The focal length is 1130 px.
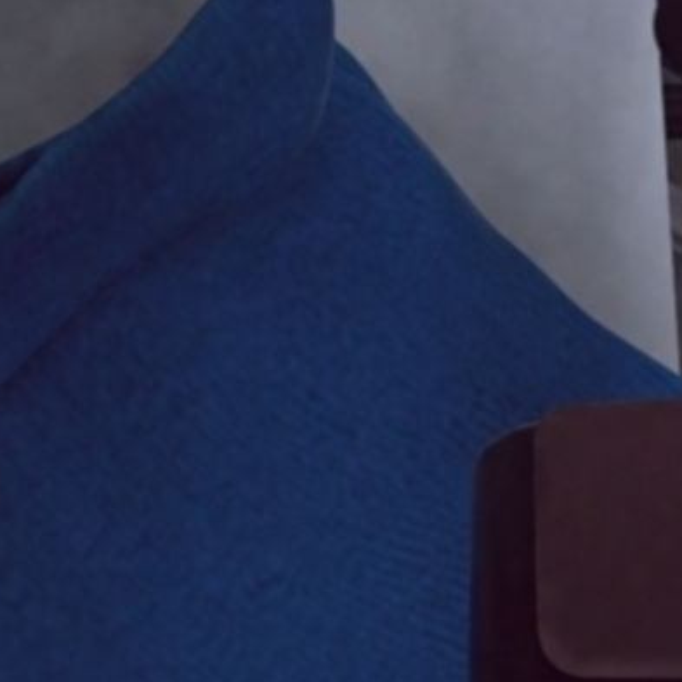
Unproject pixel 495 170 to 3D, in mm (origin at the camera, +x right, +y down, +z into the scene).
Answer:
(35, -39, 261)

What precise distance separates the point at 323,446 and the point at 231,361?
0.020 m

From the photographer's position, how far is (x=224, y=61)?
155 mm

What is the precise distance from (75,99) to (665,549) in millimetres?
141

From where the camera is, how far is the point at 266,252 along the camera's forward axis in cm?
18.2

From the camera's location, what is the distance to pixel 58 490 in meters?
0.151

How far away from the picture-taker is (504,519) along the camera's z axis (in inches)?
3.59

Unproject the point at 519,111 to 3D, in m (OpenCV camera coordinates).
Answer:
(0.042, -0.055, 0.275)

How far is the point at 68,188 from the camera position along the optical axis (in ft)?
0.453

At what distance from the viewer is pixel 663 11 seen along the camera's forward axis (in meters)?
0.150

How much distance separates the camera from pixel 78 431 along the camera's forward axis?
0.509 feet

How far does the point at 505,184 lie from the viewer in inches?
10.28

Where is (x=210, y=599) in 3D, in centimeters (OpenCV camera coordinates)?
(-1.9, 3.7, 16.0)

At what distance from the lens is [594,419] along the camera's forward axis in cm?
9.0

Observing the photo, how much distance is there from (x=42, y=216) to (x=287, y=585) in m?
0.067

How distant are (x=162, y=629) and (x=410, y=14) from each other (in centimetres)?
16.2

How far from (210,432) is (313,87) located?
5.6cm
